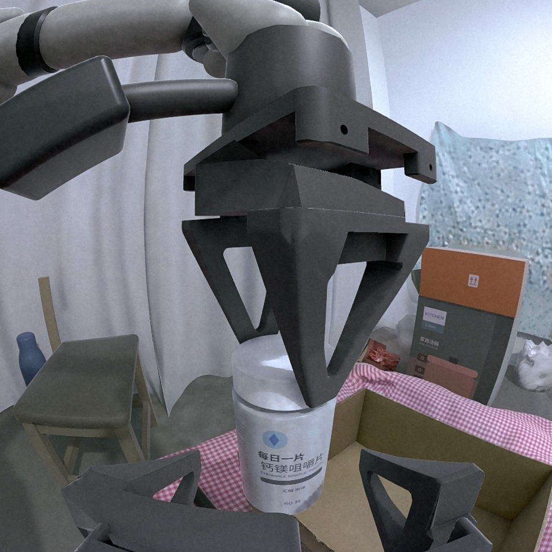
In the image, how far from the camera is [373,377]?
0.514 m

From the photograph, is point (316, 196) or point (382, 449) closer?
point (316, 196)

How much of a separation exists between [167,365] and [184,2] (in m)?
1.118

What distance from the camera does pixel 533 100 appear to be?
82.8 centimetres

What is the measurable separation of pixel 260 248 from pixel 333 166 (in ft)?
0.201

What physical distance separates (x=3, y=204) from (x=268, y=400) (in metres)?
1.180

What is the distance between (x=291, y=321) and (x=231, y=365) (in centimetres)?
131.9

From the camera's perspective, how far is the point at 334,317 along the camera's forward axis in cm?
157.6

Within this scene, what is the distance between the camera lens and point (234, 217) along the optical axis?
0.418 feet

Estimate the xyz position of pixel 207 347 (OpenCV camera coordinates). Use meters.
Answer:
(-0.331, 0.347, 1.272)

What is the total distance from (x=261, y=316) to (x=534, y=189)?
171.7 cm

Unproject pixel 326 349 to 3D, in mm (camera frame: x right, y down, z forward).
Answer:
(24, 35, 125)

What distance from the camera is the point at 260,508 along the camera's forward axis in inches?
4.58

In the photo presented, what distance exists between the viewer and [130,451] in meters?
0.483

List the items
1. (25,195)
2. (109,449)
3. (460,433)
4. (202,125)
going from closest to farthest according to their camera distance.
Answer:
(25,195), (460,433), (109,449), (202,125)

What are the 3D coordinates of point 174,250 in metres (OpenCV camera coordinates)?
(-0.390, -0.097, 1.002)

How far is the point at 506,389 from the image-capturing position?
97.5 cm

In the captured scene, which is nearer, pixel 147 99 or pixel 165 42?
pixel 147 99

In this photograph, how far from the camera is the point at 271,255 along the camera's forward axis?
66 millimetres

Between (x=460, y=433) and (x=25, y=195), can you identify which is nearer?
(x=25, y=195)

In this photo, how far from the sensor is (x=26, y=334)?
27.58 inches

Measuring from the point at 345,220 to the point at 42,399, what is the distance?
2.340 feet

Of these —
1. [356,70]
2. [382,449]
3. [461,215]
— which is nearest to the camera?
[382,449]
